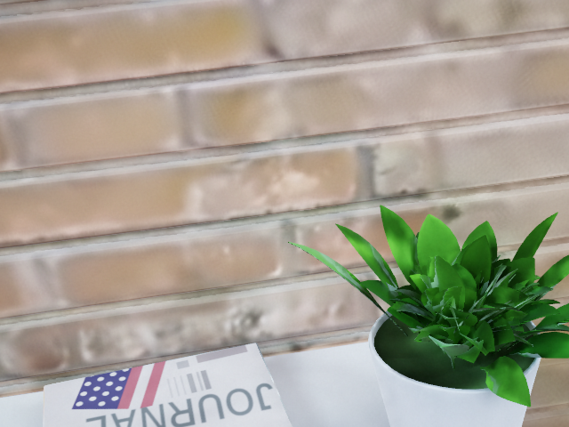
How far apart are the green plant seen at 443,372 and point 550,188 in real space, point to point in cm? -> 23.4
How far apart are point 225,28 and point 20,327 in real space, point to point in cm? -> 29.1
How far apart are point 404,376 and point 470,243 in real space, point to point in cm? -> 10.3
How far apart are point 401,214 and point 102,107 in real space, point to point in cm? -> 25.1
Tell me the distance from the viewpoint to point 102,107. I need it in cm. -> 61.1
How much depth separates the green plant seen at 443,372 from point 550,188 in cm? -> 16.1
